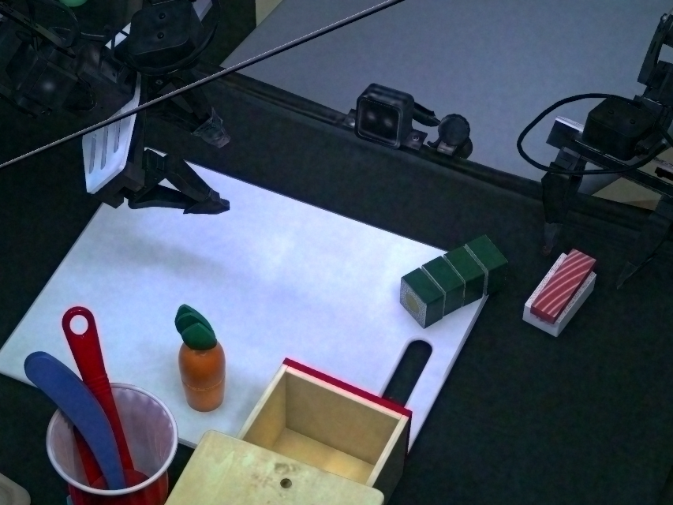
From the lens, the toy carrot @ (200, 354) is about 140 cm away.
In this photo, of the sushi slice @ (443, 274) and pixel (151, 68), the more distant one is the sushi slice @ (443, 274).
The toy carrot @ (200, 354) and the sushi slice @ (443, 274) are 24 cm apart.
